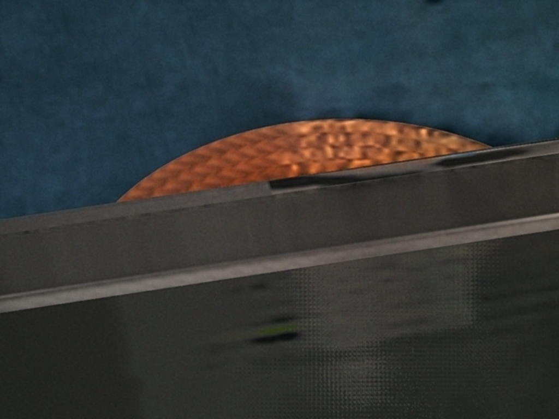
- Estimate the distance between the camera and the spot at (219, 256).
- 489 millimetres or so.
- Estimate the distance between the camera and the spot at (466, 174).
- 499 millimetres or so.
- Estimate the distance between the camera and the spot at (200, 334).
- 472 millimetres or so.
